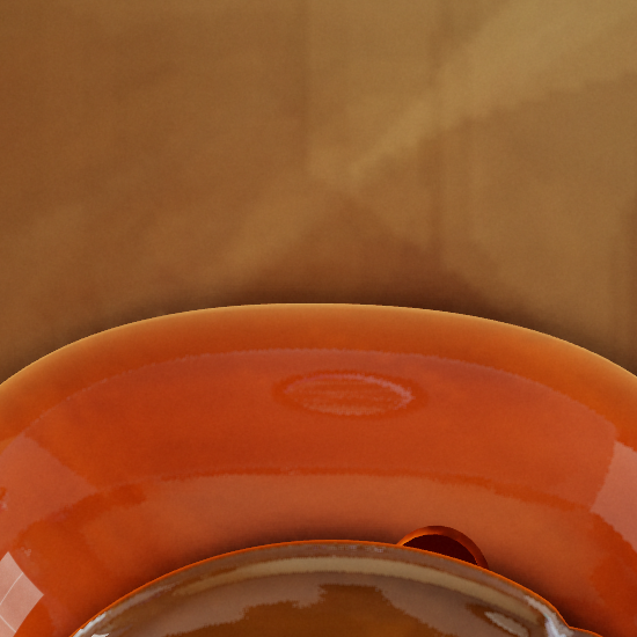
- what is distance of the point at (558, 95) to the camera
Answer in mm.
= 188
- Estimate the camera's range to the point at (368, 167). Answer in mm.
= 190
- The point at (102, 109) and the point at (612, 378): distance (mm)?
= 62
- Work out how far the point at (102, 109) is from the camera's viewpoint. Answer in mm.
= 189
- What's the depth to the point at (359, 21) (mm)?
= 186
- How far away does the point at (612, 378) sit from the point where this was shot (mm)?
= 163
